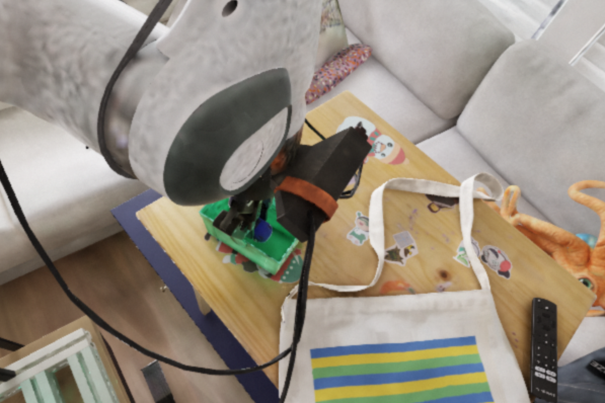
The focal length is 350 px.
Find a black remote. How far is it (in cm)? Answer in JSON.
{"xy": [539, 365], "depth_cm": 51.1}
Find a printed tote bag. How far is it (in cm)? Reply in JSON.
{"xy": [453, 367], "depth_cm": 50.4}
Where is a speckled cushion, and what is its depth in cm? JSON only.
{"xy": [357, 57], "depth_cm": 155.1}
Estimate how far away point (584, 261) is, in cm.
107.5
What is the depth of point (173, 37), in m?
0.189
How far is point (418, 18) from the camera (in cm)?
141.7
